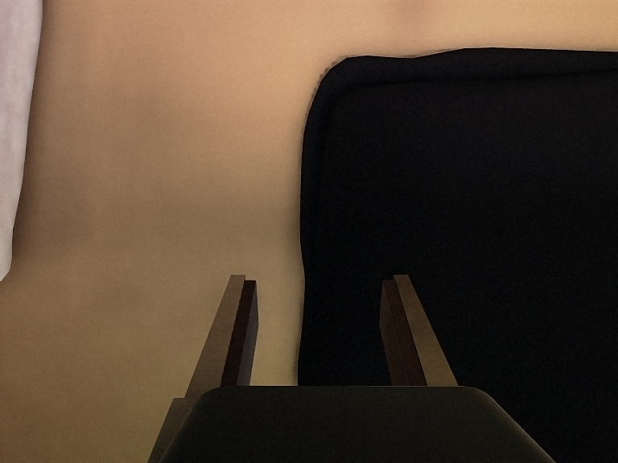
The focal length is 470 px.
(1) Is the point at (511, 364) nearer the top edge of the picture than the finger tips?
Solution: No.
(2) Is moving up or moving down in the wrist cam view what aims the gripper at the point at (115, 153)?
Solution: Up.
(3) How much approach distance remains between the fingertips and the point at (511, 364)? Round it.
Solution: 3 cm.
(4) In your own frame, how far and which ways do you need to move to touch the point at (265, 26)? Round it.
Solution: 2 cm to the left, 6 cm up and 7 cm forward.
